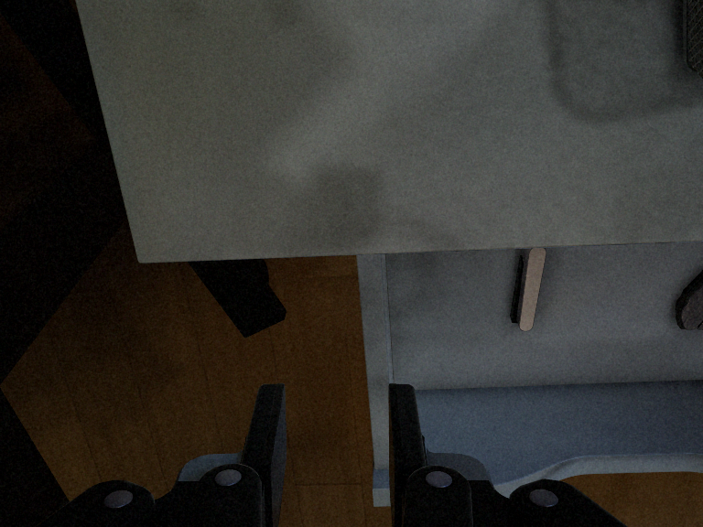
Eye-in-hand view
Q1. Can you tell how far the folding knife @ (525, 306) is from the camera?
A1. 441 mm

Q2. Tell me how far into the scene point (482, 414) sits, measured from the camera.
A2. 471 mm

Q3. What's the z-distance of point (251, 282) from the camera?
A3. 1006 mm

